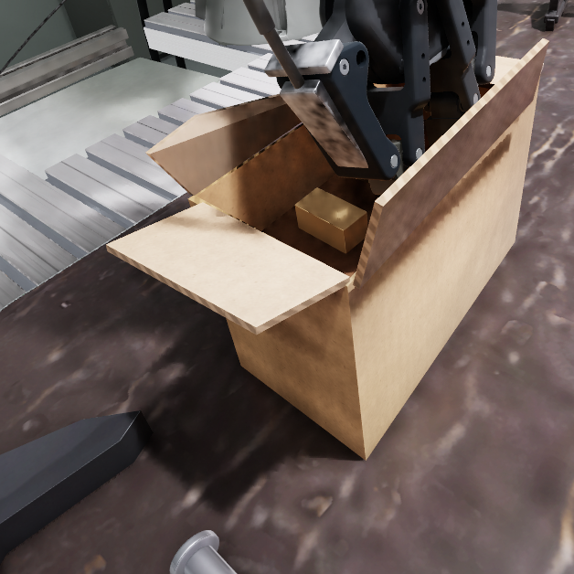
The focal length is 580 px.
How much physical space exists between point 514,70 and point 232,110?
12.1cm

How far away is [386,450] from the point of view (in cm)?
28.6

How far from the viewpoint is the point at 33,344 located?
1.250ft

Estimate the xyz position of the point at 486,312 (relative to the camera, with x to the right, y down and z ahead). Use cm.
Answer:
(12.0, 1.5, 34.2)

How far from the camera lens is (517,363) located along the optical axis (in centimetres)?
31.2

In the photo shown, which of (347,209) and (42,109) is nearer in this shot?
(347,209)

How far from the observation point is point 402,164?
0.246 metres

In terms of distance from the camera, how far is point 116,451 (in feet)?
0.955

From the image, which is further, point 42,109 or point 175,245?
point 42,109

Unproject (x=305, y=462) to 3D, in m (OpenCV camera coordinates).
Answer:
(0.009, 0.088, 0.289)

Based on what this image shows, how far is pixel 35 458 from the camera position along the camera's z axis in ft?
0.948

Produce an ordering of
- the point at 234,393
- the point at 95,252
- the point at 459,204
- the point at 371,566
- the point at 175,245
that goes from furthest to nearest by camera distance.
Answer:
the point at 95,252, the point at 234,393, the point at 459,204, the point at 371,566, the point at 175,245

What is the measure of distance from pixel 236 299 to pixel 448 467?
0.150m

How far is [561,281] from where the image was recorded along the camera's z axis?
352 millimetres

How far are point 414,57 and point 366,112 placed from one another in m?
0.034

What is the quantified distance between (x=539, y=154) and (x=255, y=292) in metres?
0.354

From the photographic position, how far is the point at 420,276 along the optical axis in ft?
0.855
